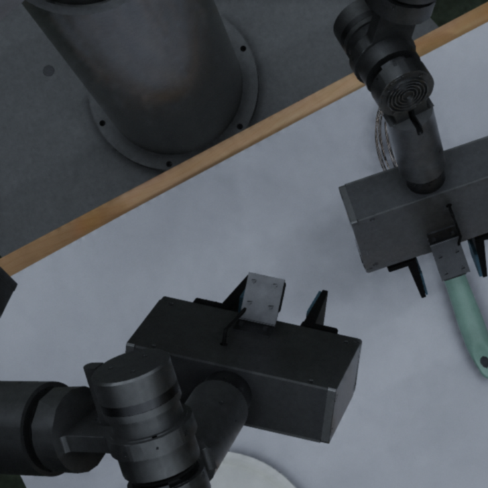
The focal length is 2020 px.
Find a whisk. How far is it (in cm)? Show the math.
Pixel: (473, 332)
Edge pixels: (460, 332), (485, 323)
Size in pixels = √((485 − 460)² + (332 − 323)²) = 27 px
Actual size ≈ 2.5 cm
Depth = focal length × actual size / size in pixels = 2020 × 2.5 / 27 = 187.0 cm
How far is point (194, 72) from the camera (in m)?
1.96
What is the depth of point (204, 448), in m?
1.31
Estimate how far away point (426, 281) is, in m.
1.99
